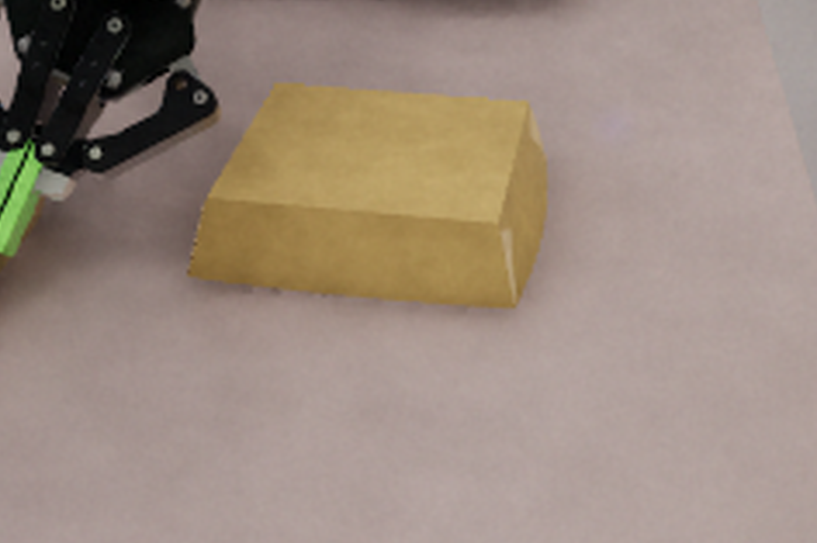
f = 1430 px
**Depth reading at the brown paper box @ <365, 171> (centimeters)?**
Around 61.3 cm.

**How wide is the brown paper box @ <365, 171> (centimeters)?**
Around 14.8 cm.

